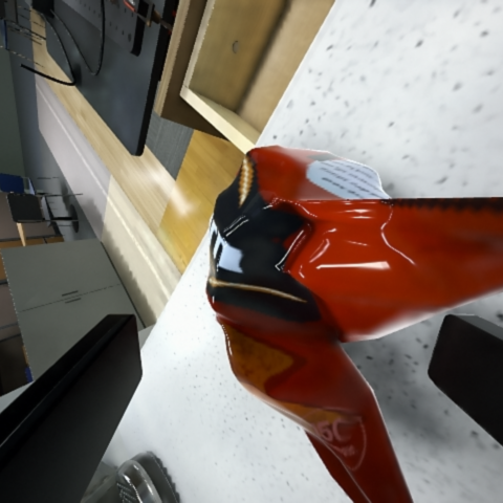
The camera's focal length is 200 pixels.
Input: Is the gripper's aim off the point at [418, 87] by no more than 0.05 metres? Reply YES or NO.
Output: NO.
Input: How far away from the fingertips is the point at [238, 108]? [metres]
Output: 0.332 metres away.
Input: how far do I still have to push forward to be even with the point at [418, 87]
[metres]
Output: Something like 0.029 metres.
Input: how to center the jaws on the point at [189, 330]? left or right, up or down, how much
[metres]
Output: That's 0.060 metres left and 0.095 metres down.
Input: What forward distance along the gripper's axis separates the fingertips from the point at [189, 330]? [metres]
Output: Looks like 0.125 metres.
